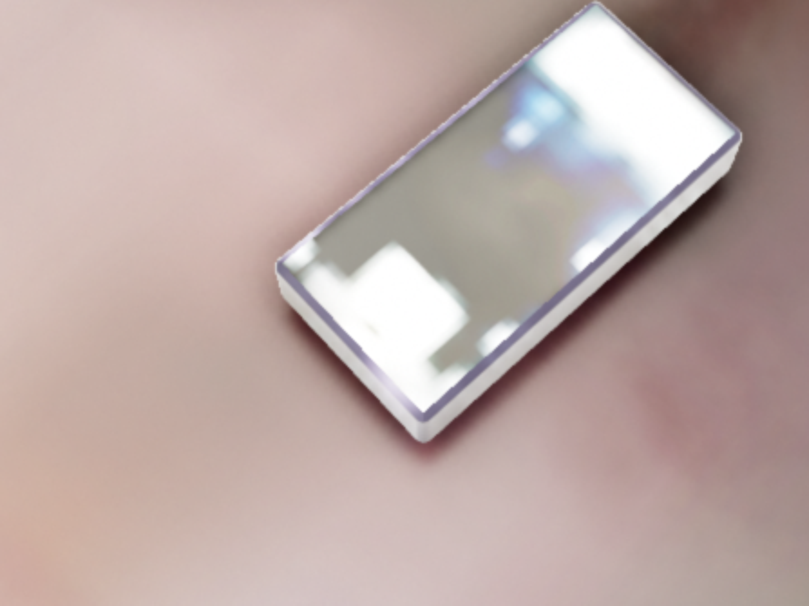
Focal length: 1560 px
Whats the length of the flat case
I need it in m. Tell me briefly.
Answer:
Physically, the flat case is about 0.107 m in length.
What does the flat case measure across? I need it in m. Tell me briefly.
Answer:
The physical width of the flat case comes out to 0.054 m.
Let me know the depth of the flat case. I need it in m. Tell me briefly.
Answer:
The depth of the flat case is 0.372 m.
